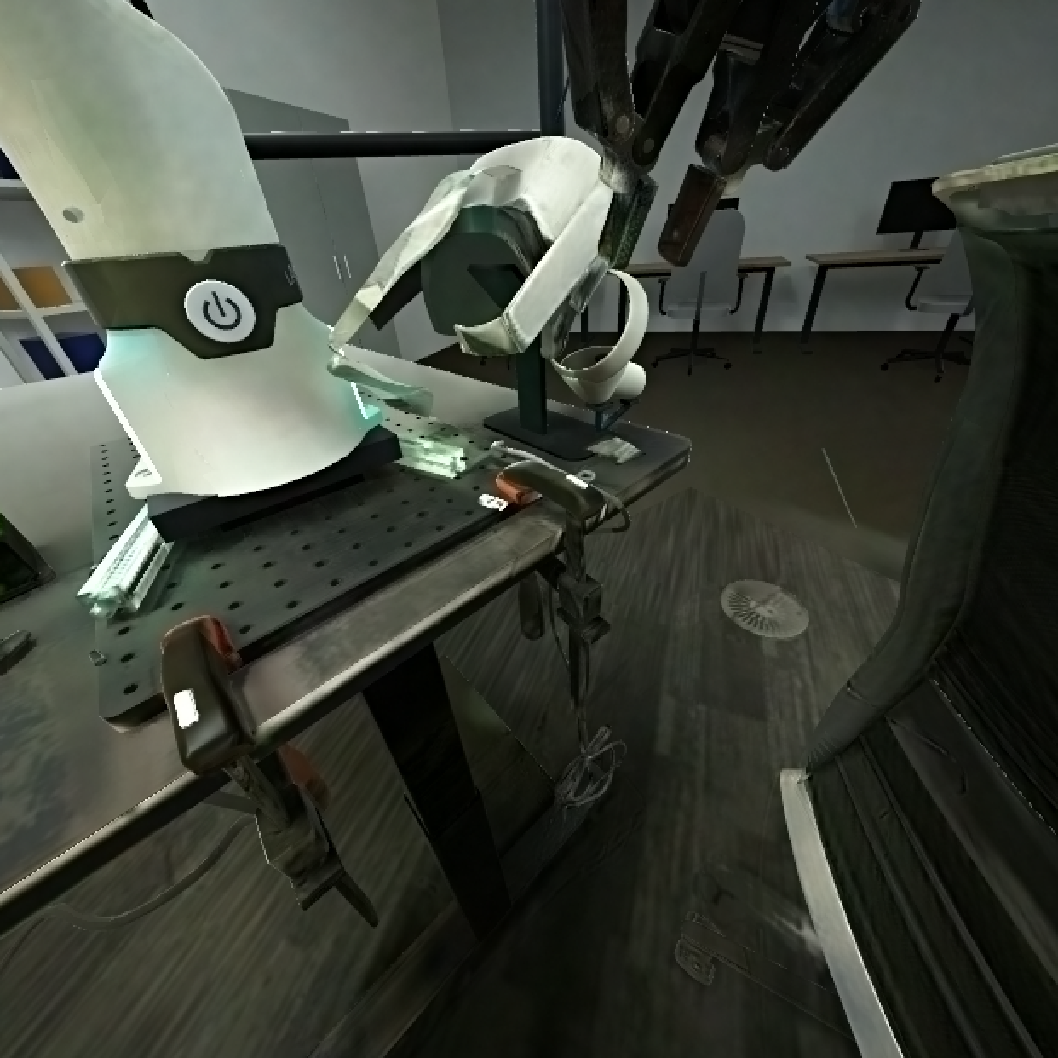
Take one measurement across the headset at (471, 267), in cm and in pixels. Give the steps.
Actual size ≈ 13.1 cm
Opposite edges: (409, 224), (568, 336)
Size in the image = sqrt((568 - 409)^2 + (336 - 224)^2) = 194 px
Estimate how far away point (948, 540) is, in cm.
29.1
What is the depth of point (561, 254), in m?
0.28
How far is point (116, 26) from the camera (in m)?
0.19
